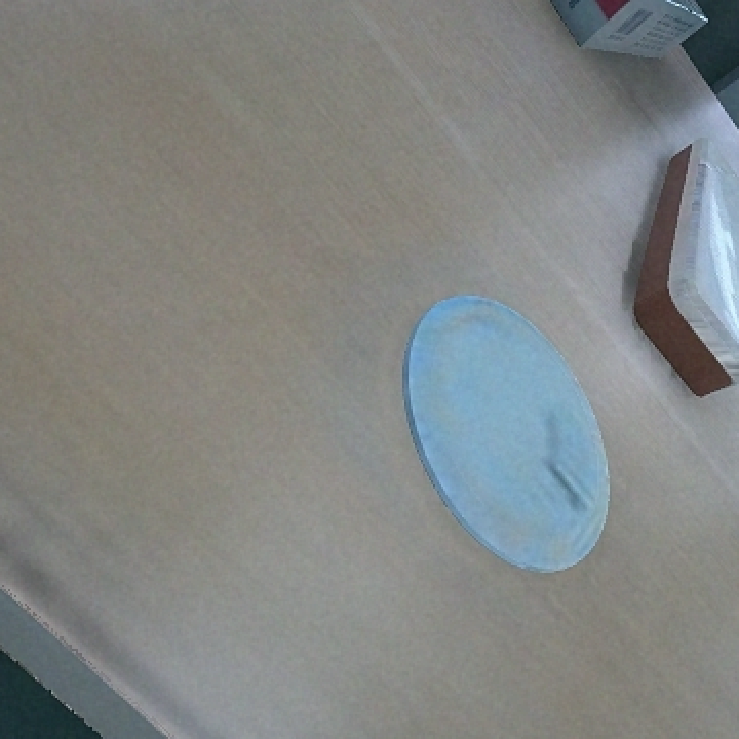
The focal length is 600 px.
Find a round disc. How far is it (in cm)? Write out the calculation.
Position in the image: (467, 393)
Opposite edges: (439, 301), (572, 566)
Size in the image = √((572 − 439)² + (566 − 301)²) = 297 px
Actual size ≈ 6.6 cm
Distance from the camera = focal length × actual size ÷ size in the image = 600 × 6.6 ÷ 297 = 13.3 cm
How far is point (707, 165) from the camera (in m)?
0.30
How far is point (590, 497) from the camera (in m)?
0.15
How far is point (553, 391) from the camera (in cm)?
15.6
